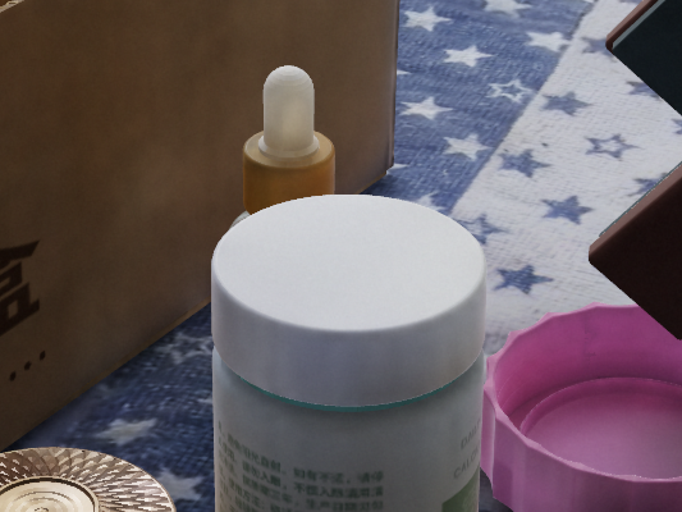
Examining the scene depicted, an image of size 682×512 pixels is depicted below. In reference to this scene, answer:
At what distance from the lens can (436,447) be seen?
1.520 ft

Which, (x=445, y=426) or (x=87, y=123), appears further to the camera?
(x=87, y=123)

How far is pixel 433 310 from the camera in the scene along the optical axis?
451 millimetres

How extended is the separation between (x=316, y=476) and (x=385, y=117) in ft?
0.79

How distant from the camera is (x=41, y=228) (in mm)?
574

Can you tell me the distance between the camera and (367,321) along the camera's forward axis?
1.469ft

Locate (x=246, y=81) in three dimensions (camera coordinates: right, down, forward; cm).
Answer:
(-2.3, -4.2, 62.4)

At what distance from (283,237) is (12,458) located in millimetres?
85

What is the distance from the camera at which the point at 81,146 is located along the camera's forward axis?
1.889 ft

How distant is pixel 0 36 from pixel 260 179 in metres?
0.06

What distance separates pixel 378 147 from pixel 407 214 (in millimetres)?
212

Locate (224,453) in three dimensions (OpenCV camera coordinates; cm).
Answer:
(-2.1, 3.6, 47.4)

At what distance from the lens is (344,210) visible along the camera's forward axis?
481mm

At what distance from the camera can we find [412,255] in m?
0.47

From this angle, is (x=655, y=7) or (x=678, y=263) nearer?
(x=678, y=263)

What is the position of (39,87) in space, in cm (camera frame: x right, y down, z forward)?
(-6.4, -3.6, 55.6)

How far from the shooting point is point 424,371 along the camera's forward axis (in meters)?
0.45

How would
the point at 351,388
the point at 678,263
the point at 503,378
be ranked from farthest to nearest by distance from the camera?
the point at 503,378 → the point at 351,388 → the point at 678,263

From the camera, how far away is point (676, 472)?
580 millimetres

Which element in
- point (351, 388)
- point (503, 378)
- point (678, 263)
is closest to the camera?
point (678, 263)

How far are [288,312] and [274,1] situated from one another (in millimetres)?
187

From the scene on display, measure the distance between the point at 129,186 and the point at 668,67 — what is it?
0.533ft
